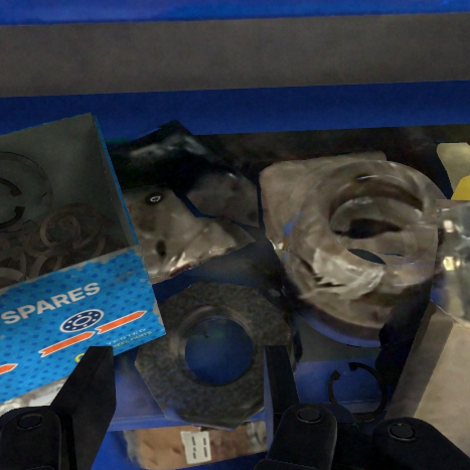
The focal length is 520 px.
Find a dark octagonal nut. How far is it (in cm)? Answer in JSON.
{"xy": [152, 355], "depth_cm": 38.8}
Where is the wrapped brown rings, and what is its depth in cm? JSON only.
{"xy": [341, 200], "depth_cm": 42.2}
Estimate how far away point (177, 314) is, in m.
0.409
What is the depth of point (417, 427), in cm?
10.7
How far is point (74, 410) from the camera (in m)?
0.120
